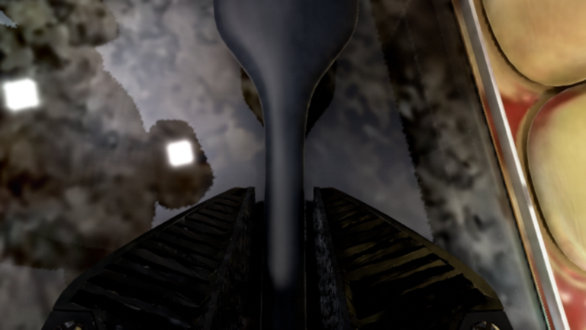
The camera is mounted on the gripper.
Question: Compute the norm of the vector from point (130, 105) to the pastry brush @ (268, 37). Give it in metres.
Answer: 0.065

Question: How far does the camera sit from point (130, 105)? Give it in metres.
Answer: 0.151

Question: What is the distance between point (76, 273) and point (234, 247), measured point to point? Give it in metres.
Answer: 0.089

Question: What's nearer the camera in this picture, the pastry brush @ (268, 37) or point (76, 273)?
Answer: pastry brush @ (268, 37)

